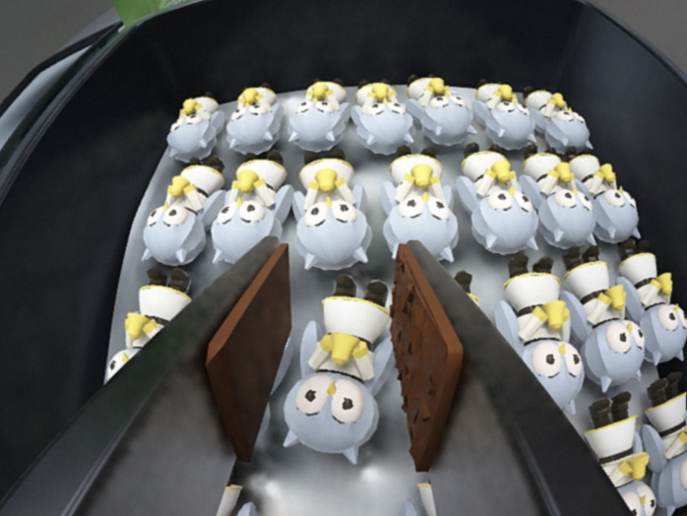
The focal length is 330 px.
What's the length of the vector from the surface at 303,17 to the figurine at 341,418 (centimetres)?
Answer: Just about 19.8 centimetres.
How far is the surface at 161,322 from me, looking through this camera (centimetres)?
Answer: It's 11.0 centimetres away.
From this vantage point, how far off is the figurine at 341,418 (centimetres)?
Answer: I'd estimate 8.3 centimetres.
